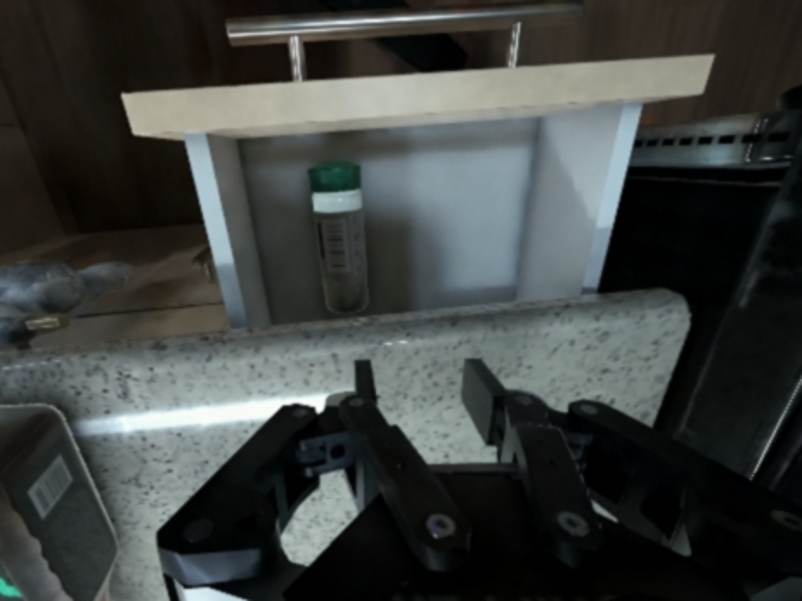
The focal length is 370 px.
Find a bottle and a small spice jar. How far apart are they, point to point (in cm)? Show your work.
Bottle: pixel (4, 477), depth ≈ 16.8 cm
Small spice jar: pixel (340, 297), depth ≈ 31.0 cm
Gap across the image ≈ 17.7 cm
Depth gap = 31.0 - 16.8 = 14.2 cm
Total distance = √(gap across the image² + depth gap²) = √(17.7² + 14.2²) = 22.7 cm
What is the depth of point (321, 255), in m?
0.302
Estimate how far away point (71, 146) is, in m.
0.862
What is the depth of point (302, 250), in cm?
32.6
